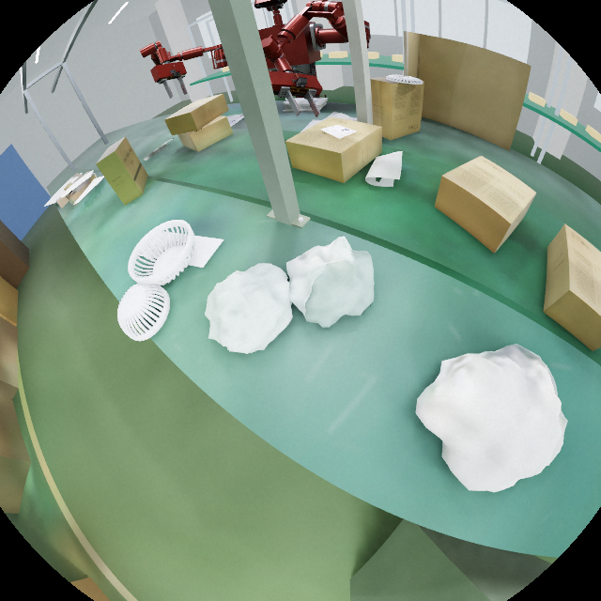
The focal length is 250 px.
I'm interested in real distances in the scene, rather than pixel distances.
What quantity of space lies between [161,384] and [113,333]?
0.629 m

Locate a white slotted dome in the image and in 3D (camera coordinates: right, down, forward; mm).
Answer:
(129, 302), at (-337, 5, 415)

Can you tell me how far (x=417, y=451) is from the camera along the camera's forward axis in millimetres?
273

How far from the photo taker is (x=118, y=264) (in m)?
0.564

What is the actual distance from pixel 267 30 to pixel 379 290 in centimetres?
126.4

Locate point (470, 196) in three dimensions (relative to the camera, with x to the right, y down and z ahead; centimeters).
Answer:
(33.0, -20.1, 38.0)

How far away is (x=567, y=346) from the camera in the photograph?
10.94 inches

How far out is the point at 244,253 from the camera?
0.494 m

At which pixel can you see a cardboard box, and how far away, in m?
(329, 162), 0.536 m

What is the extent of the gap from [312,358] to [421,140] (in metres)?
0.792

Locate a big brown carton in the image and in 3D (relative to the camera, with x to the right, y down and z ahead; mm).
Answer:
(470, 81), at (618, -799, 510)

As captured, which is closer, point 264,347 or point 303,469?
point 264,347

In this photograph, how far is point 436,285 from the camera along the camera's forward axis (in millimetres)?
393

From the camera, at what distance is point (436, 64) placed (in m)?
0.541

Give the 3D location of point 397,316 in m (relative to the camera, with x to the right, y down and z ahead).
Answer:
(0.154, 0.026, 0.377)

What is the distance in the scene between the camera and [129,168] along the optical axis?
0.658m

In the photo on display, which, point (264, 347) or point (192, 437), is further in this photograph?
point (192, 437)

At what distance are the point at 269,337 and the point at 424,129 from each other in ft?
3.044

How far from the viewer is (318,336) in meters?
0.382

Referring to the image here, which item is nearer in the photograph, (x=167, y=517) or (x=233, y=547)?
(x=233, y=547)
